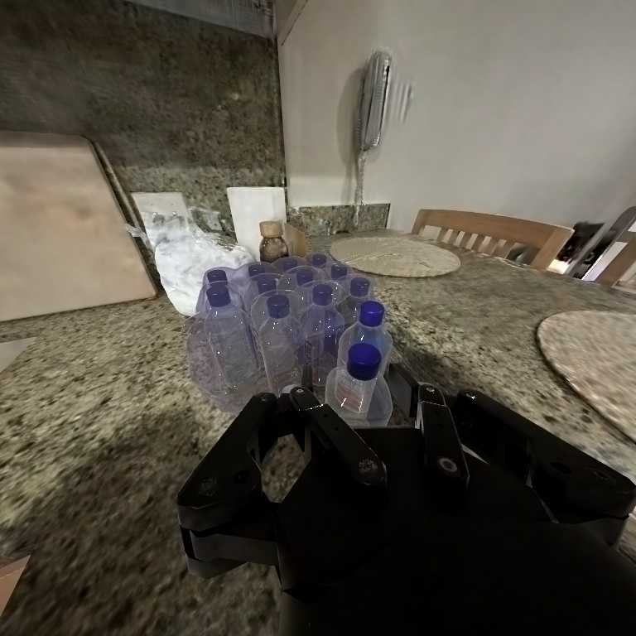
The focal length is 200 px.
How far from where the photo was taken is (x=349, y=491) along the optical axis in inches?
2.43

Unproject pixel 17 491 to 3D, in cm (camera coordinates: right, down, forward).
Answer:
(-35.2, 20.3, 23.5)

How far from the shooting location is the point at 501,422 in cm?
9.1

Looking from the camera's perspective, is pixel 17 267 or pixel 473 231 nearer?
pixel 17 267

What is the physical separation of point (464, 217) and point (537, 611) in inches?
37.70

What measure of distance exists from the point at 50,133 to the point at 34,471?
0.631m

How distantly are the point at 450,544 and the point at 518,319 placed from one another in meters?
0.436

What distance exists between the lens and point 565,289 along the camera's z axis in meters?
0.427

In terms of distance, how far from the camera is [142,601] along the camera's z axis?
0.175 meters

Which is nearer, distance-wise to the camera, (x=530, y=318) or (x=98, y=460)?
(x=98, y=460)

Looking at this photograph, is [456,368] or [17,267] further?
[17,267]

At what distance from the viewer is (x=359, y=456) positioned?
0.067 metres

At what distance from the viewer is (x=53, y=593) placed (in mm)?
178

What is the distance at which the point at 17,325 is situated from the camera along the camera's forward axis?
19.47 inches

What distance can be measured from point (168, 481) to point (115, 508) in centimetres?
5.0

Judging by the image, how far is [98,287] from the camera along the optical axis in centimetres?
54.8

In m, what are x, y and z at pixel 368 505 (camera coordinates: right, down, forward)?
(0.015, 0.054, 0.058)
